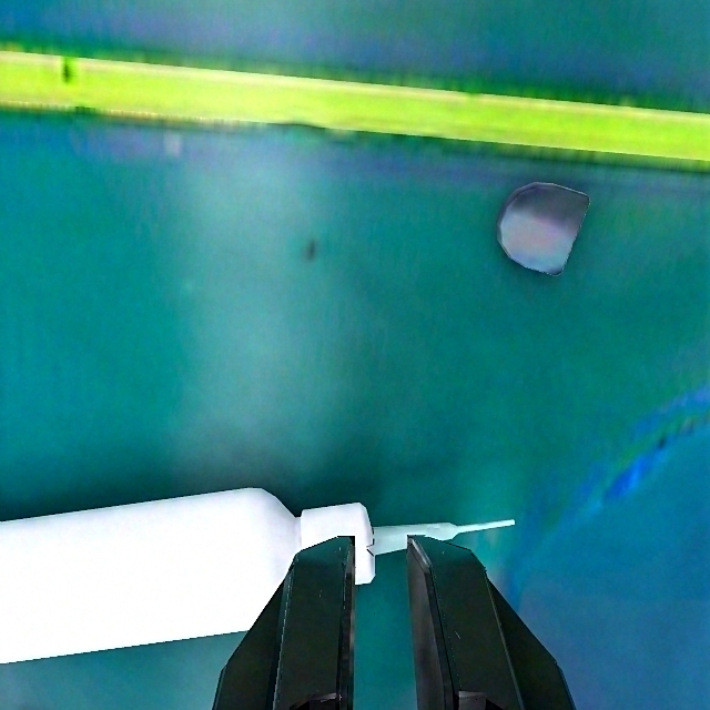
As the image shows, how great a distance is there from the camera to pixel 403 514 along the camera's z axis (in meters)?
0.204

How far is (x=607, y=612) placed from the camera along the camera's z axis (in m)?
0.217

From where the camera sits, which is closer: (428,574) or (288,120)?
(428,574)

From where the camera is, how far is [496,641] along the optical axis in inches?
3.69

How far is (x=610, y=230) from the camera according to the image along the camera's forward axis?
0.178 meters

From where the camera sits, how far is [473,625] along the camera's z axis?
0.317 ft

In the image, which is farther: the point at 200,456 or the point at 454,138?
the point at 200,456

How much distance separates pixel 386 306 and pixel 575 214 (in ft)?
0.151

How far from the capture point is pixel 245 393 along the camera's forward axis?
0.190m

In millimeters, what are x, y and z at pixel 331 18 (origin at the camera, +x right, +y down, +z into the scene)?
(-5, -68, 160)

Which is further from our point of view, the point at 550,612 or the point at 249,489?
the point at 550,612

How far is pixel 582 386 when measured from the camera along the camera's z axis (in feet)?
0.631

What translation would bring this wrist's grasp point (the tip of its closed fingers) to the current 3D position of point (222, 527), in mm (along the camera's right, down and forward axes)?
(-34, 4, 34)

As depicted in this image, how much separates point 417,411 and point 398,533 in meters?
0.030

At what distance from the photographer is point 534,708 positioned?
9.2 cm

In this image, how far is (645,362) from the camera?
0.191 meters

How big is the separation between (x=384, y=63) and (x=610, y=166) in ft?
0.178

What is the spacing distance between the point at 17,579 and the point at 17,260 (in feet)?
0.230

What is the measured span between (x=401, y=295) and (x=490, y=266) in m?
0.021

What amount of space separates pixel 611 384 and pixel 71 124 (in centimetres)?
13.6

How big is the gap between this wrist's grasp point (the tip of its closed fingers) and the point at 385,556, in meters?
0.070

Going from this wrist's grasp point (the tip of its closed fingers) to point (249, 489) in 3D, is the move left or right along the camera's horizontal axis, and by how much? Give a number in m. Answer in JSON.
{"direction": "left", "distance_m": 0.030}

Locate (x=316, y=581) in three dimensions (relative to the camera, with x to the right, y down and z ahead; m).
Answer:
(-0.005, 0.030, 0.105)

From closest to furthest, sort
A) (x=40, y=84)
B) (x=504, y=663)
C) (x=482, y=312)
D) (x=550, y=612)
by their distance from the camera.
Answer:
(x=504, y=663) → (x=40, y=84) → (x=482, y=312) → (x=550, y=612)

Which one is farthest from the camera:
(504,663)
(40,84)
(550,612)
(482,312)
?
(550,612)

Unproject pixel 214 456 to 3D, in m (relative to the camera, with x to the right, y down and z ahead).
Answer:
(-0.035, 0.025, 0.196)

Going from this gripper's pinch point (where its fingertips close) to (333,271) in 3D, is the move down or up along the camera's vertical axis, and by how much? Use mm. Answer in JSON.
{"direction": "up", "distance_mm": 53}
